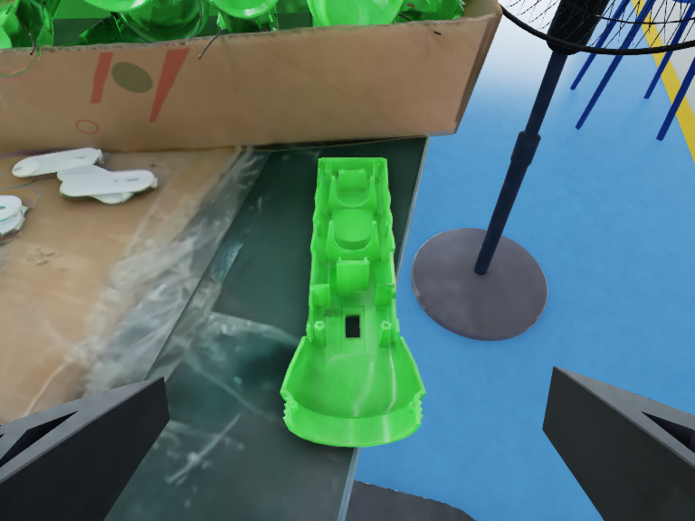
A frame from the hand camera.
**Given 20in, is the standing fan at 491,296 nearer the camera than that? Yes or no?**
no

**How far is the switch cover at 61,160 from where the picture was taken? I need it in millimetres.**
approximately 254mm

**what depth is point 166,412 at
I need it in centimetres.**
approximately 9.0cm

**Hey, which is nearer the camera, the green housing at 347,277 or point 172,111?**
the green housing at 347,277

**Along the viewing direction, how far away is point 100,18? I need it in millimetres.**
approximately 404mm

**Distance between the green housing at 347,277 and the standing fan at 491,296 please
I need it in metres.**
approximately 0.912m

